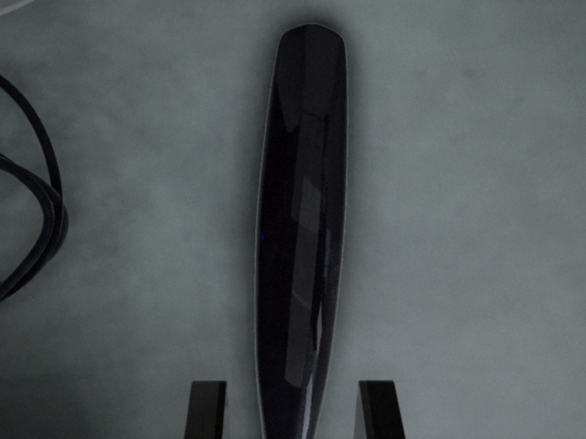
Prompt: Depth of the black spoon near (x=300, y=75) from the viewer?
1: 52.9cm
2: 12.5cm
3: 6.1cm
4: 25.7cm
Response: 2

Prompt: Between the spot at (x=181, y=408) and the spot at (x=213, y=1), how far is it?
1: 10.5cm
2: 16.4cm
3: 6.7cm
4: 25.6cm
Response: 1

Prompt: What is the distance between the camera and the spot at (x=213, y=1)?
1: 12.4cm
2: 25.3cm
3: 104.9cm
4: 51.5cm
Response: 1

